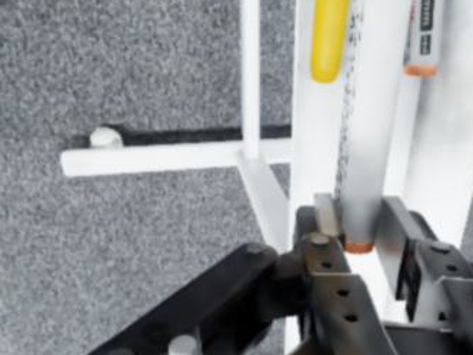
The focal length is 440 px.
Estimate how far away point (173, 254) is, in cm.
112.3
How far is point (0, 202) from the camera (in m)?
0.98
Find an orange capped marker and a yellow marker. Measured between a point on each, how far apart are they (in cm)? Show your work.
Orange capped marker: pixel (360, 161), depth ≈ 14.6 cm
Yellow marker: pixel (332, 15), depth ≈ 17.8 cm
Offset across the image ≈ 6.3 cm
Depth offset = 17.8 - 14.6 = 3.2 cm
Straight-line distance = √(offset across the image² + depth offset²) = √(6.3² + 3.2²) = 7.1 cm
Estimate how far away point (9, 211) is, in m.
1.00
